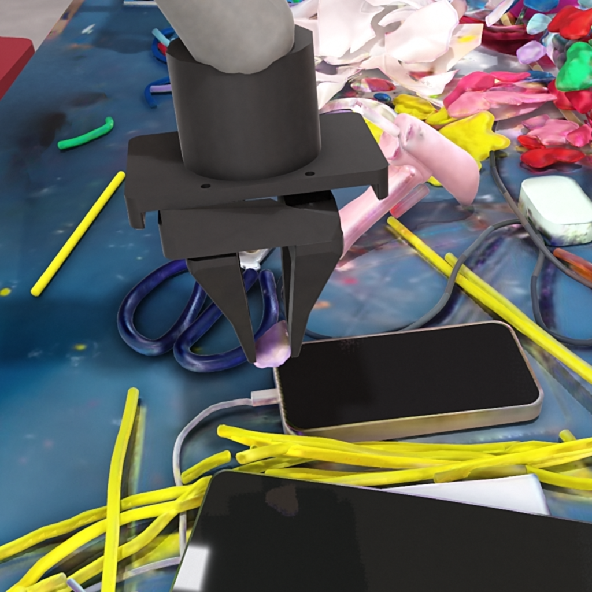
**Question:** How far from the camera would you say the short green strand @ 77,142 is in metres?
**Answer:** 0.736

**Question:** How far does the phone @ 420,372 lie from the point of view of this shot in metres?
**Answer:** 0.506

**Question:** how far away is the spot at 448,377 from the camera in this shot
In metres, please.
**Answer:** 0.502

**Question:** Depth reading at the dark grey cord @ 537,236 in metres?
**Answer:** 0.611

